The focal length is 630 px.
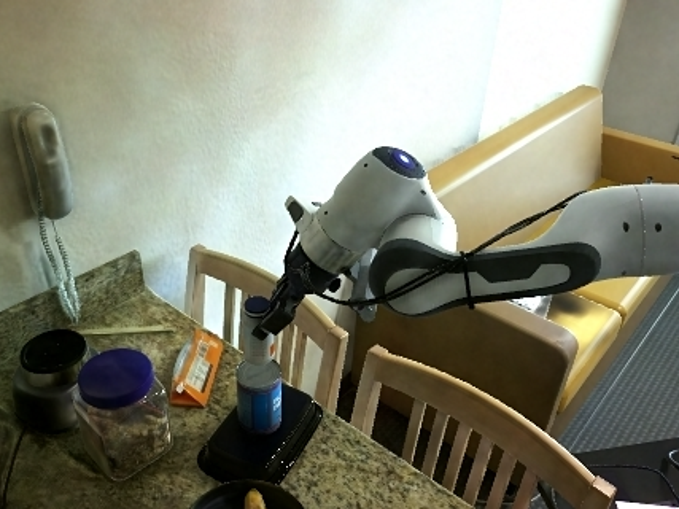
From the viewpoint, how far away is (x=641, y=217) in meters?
0.721

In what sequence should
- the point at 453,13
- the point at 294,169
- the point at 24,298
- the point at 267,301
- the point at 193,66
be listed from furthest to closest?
1. the point at 453,13
2. the point at 294,169
3. the point at 193,66
4. the point at 24,298
5. the point at 267,301

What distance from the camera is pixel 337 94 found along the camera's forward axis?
5.775ft

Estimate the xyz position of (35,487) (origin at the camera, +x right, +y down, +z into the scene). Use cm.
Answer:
(-48.5, 37.2, 98.7)

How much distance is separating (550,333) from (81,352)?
128.4 cm

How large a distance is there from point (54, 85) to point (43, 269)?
363mm

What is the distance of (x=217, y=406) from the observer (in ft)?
3.788

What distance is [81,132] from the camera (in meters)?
1.181

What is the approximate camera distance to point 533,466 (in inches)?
41.53

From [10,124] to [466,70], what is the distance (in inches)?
65.65

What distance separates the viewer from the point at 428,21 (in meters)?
1.982

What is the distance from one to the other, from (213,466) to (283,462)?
0.376 ft

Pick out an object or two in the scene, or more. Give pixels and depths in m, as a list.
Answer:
- orange snack package (204, 366): 1.208 m
- clear jar (139, 431): 0.979 m
- wooden chair (536, 449): 1.043 m
- telephone handset (48, 169): 1.084 m

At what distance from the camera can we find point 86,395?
93.1cm

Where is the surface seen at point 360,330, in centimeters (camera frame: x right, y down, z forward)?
(7.4, 27.4, 229.2)

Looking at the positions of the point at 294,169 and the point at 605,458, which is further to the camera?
the point at 294,169

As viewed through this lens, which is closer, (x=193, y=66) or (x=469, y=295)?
(x=469, y=295)

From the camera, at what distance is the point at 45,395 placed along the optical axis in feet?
3.437
